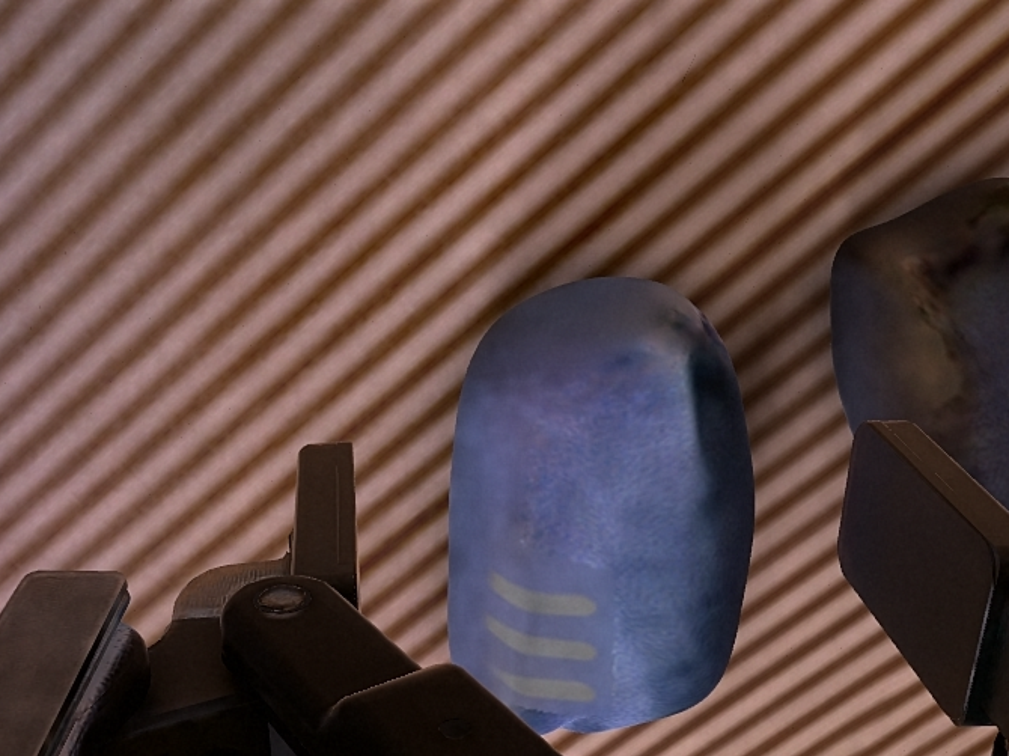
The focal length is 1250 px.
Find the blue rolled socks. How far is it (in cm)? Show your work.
Position in the image: (633, 612)
Edges: (600, 277), (600, 731)
Size in pixels = 731 - 277 = 454 px
Actual size ~ 8.4 cm
Distance = focal length * actual size / size in pixels = 1250 * 8.4 / 454 = 23.1 cm
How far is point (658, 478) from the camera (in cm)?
20.9
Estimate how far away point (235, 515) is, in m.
0.260
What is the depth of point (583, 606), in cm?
22.1
